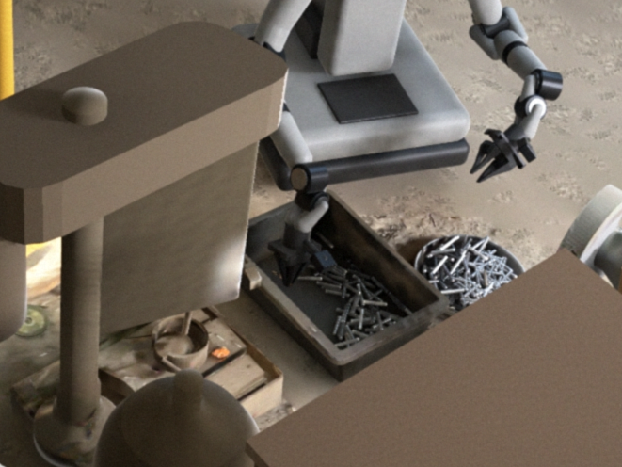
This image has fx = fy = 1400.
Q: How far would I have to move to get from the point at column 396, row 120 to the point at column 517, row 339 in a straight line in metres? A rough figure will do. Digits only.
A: 1.3
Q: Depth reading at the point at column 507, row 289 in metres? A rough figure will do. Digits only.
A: 2.1
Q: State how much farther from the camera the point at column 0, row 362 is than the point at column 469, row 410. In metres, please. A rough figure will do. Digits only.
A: 0.9
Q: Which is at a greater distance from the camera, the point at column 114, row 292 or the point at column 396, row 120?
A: point at column 396, row 120
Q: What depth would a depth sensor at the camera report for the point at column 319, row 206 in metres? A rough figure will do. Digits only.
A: 2.9
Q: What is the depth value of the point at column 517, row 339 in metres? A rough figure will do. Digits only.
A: 2.0
